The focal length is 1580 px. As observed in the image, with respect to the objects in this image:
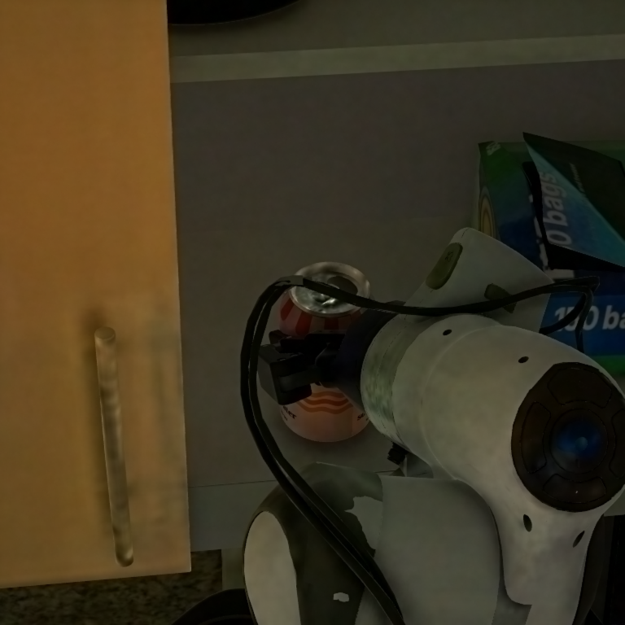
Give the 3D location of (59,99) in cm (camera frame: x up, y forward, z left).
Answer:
(11.2, 83.4, 13.4)

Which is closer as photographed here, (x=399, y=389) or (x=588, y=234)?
(x=399, y=389)

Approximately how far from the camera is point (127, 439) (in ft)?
3.322

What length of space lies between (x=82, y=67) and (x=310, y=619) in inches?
12.07

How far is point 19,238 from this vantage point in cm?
89.2

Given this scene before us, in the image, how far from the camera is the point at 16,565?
1.081m

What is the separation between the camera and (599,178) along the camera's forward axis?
1198 mm

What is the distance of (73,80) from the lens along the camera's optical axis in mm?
827

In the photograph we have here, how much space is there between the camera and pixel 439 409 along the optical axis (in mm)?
803

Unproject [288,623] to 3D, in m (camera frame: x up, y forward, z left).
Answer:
(-0.151, 0.767, 0.012)

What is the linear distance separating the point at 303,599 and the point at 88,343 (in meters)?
0.263

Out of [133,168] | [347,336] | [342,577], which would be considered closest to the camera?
[342,577]

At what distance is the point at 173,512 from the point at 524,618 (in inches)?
13.24

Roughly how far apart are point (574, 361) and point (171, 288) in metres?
0.270

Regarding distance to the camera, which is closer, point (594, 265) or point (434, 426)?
point (434, 426)

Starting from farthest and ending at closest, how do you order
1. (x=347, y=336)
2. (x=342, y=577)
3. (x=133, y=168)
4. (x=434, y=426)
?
(x=347, y=336) > (x=133, y=168) > (x=434, y=426) > (x=342, y=577)

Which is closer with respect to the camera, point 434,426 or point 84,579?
point 434,426

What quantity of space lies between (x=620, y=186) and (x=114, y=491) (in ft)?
1.525

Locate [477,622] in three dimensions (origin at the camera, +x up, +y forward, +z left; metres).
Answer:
(-0.154, 0.786, -0.082)

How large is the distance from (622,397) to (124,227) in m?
0.301

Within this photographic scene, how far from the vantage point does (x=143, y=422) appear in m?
1.004

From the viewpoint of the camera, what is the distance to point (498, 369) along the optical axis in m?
0.774

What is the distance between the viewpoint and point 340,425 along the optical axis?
1.088 m
